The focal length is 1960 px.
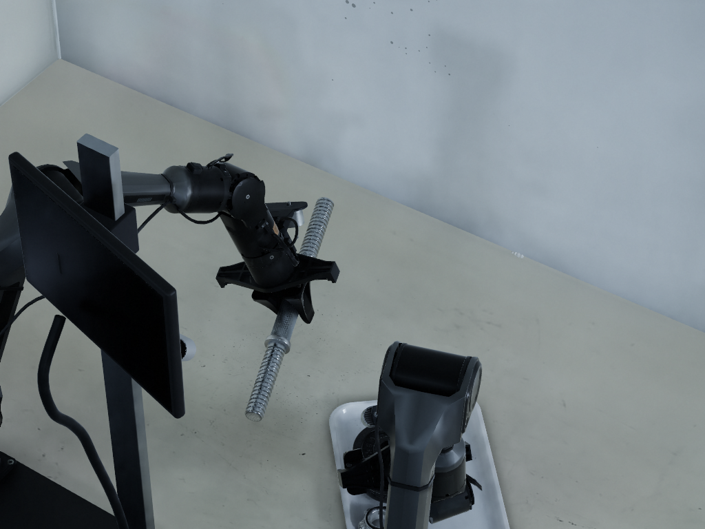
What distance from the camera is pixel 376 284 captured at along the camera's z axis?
273.0cm

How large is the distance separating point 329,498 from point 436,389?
49.3 cm

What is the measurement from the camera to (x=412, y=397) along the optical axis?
200.3 cm

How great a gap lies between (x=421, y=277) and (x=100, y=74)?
2.152 ft

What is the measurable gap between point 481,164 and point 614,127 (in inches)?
9.42

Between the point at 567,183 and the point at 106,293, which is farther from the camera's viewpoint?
the point at 567,183

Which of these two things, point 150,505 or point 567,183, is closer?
point 150,505

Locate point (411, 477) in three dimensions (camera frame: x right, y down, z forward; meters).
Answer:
(0.060, 0.218, 2.010)

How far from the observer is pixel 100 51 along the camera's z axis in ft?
9.892

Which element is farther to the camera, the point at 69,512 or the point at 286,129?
the point at 286,129

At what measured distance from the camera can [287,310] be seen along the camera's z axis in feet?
8.243

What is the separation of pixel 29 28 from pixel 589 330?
97.6cm

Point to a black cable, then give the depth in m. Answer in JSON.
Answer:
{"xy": [48, 403], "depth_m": 1.883}

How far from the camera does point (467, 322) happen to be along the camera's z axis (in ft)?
8.794

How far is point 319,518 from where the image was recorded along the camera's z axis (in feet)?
7.997

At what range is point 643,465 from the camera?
8.218 ft

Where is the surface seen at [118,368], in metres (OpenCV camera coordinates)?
(-0.236, 0.105, 1.978)

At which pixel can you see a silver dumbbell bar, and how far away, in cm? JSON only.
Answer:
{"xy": [261, 396], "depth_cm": 243.5}

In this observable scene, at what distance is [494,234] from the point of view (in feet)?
9.126
